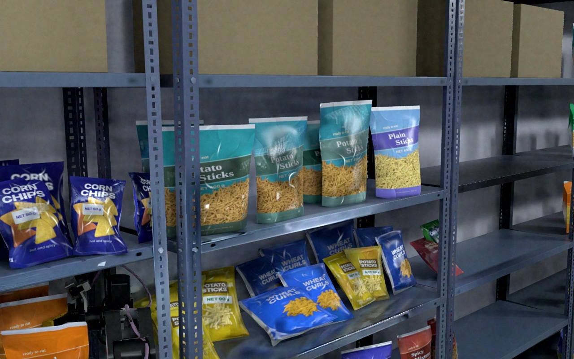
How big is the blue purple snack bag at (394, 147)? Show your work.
True size ≈ 29.9 cm
Edges: (394, 106), (395, 197)
Size in the image = √((395 - 394)² + (197 - 106)²) = 91 px
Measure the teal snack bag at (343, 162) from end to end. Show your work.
True size ≈ 31.4 cm
Edges: (342, 205), (346, 101)
Size in the image = √((346 - 342)² + (205 - 101)²) = 104 px
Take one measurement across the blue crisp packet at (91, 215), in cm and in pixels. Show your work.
True size ≈ 10.7 cm
Edges: (70, 216), (121, 214)
Size in the image = √((121 - 70)² + (216 - 214)²) = 51 px
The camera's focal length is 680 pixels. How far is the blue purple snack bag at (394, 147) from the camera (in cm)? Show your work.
Distance = focal length · true size / size in the image = 680 · 29.9 / 91 = 223.4 cm
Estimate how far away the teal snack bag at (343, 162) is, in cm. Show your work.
Distance = focal length · true size / size in the image = 680 · 31.4 / 104 = 205.3 cm
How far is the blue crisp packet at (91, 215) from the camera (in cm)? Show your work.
Distance = focal length · true size / size in the image = 680 · 10.7 / 51 = 142.7 cm
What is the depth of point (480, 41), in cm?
257.7
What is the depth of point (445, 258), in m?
2.402
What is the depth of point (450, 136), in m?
2.321
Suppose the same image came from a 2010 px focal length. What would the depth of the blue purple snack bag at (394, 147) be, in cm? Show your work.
Distance = focal length · true size / size in the image = 2010 · 29.9 / 91 = 660.4 cm
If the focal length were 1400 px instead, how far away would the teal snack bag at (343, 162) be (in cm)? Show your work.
Distance = focal length · true size / size in the image = 1400 · 31.4 / 104 = 422.7 cm
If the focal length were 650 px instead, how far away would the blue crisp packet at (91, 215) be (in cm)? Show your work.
Distance = focal length · true size / size in the image = 650 · 10.7 / 51 = 136.4 cm
